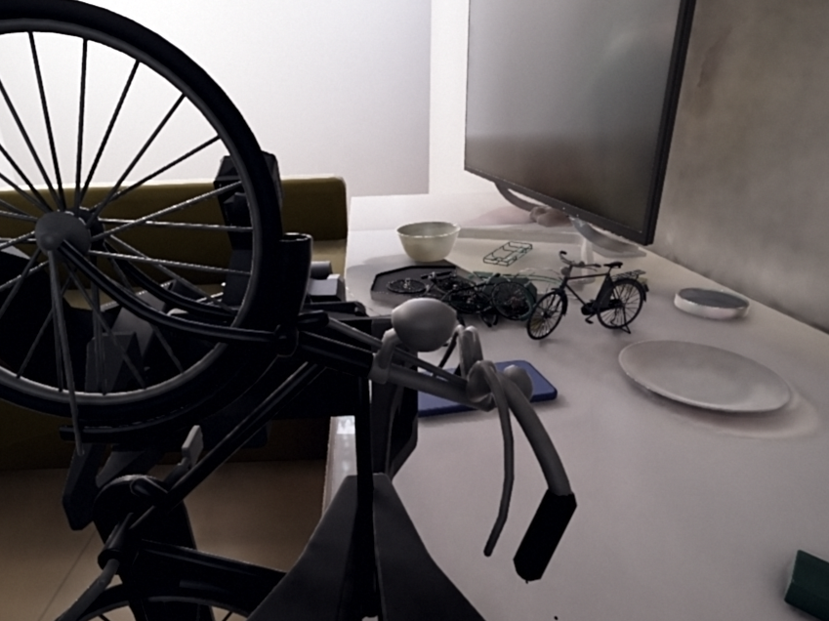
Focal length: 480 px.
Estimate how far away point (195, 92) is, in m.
0.07
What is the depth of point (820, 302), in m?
0.60
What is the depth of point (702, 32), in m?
0.79
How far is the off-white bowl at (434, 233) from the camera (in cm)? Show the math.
Real size ≈ 10.6 cm
Edges: (400, 241), (455, 241)
Size in the image = 455 - 400 = 55 px
Distance = focal length * real size / size in the image = 480 * 10.6 / 55 = 92.5 cm
